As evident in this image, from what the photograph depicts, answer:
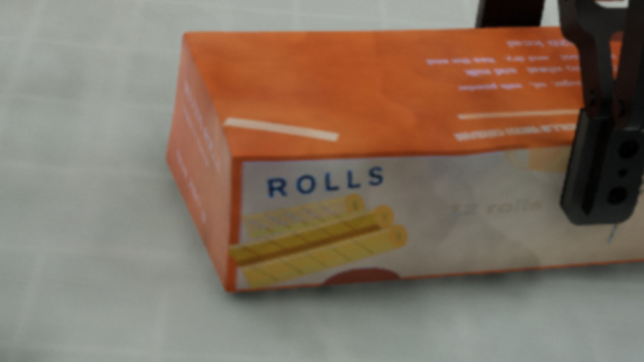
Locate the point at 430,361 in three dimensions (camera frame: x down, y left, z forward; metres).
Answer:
(0.052, -0.031, 0.390)

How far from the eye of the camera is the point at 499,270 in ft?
1.407

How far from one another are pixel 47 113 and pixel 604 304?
0.208 metres

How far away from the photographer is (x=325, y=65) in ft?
1.436

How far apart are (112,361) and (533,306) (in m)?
0.130

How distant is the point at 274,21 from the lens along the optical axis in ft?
1.889

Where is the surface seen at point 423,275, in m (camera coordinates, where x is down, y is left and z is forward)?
(0.029, -0.032, 0.422)

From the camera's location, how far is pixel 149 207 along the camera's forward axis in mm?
444

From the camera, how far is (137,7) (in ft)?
1.884

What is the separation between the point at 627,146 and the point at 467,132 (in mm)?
47

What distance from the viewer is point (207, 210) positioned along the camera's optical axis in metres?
0.419

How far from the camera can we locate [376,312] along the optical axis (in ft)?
1.337

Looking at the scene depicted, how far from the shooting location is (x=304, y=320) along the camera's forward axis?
0.401m
